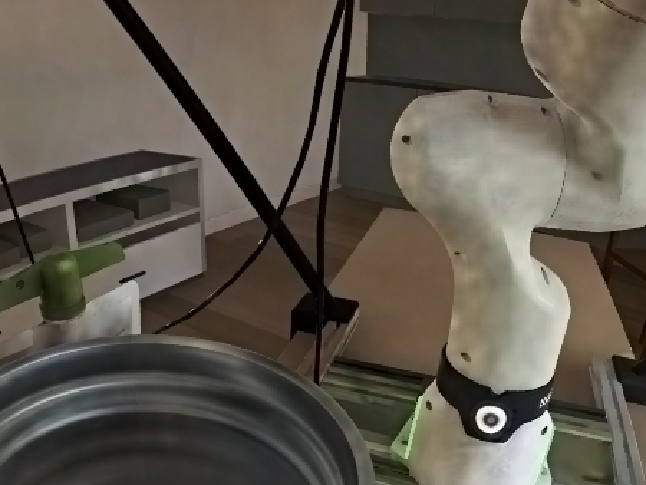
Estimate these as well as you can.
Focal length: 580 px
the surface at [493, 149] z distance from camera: 421 millimeters
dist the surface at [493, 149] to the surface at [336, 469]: 347 millimeters
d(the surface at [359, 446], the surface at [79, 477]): 87 millimeters
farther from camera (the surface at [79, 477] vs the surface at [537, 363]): The surface at [537, 363]
